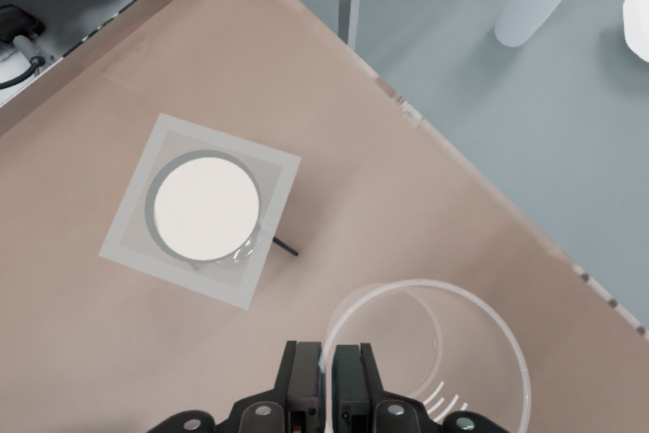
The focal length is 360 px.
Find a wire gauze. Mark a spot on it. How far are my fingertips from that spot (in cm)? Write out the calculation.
Where the fingertips would meet: pixel (329, 366), depth: about 16.1 cm
Wire gauze: pixel (197, 222), depth: about 28.7 cm
Ahead = object depth - fingertip depth = 28.7 - 16.1 = 12.6 cm
Right of the fingertips: about -10.4 cm
Down from the fingertips: about -6.2 cm
Total distance = sqrt(ahead^2 + right^2 + down^2) = sqrt(12.6^2 + (-10.4)^2 + (-6.2)^2) = 17.5 cm
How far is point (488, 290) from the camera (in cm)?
40.0
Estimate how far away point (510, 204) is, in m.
0.417
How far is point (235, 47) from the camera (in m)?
0.452
